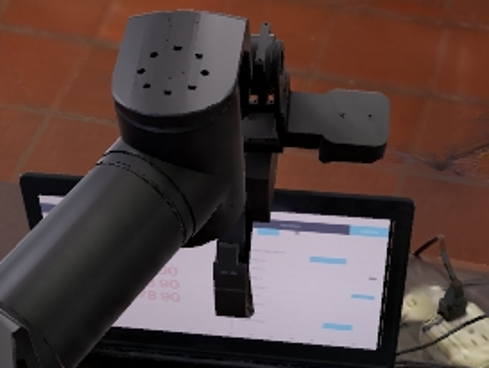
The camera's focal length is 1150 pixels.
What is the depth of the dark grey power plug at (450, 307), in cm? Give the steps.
True span ≈ 3.9 cm
Edge pixels: (444, 319), (463, 288)
Span in the image = √((463 − 444)² + (319 − 288)²) = 36 px
Depth = focal length × true span / span in the image = 1150 × 3.9 / 36 = 124.6 cm
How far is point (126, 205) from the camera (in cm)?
68.3
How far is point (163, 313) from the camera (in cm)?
113.5
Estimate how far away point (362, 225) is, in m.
0.999
